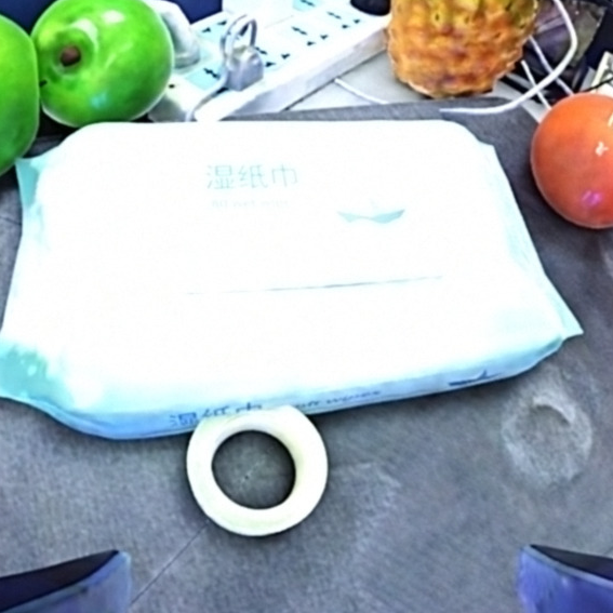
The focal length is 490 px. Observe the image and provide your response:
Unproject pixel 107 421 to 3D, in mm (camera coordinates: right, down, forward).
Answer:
(-62, 37, 144)

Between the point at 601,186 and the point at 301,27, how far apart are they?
0.227m

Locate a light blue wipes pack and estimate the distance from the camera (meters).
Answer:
(369, 301), 0.172 meters

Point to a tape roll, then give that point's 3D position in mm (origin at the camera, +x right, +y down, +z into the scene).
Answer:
(306,455), at (0, 49, 157)

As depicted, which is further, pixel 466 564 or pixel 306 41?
pixel 306 41

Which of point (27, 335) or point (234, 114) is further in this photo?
point (234, 114)

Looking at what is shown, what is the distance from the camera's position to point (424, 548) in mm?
163

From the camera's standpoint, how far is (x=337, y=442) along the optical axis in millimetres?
179

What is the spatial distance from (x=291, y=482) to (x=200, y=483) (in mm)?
36

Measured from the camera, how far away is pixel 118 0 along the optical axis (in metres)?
0.190

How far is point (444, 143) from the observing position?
207 millimetres

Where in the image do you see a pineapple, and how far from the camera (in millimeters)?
(451,7), 256 millimeters

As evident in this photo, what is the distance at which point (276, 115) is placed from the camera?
265 mm

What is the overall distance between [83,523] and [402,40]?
0.328 meters

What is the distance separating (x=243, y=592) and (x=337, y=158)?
164 millimetres

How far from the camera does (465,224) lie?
7.42 inches

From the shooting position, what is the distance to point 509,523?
6.72 inches

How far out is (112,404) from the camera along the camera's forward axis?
14.3cm

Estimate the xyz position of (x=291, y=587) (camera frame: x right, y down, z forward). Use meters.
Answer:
(-0.005, 0.097, 0.151)

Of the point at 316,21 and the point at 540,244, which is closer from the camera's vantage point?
the point at 540,244
